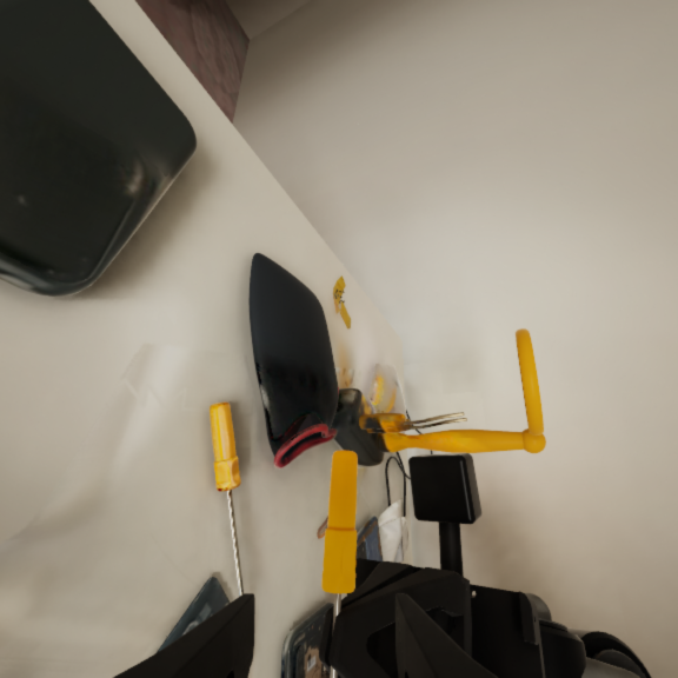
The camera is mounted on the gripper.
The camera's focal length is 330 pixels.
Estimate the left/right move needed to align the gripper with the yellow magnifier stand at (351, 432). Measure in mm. Right 6 mm
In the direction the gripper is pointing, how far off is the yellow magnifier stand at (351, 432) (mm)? 255 mm
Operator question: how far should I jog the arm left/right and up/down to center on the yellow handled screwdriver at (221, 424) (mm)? Left 75 mm / up 21 mm
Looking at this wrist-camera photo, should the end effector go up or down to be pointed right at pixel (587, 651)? Down
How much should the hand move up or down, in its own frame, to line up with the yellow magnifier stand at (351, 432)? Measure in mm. Down 17 mm
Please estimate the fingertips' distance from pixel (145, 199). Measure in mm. 198 mm
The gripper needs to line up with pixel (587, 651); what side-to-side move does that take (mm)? Right 170 mm
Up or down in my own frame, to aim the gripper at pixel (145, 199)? Up
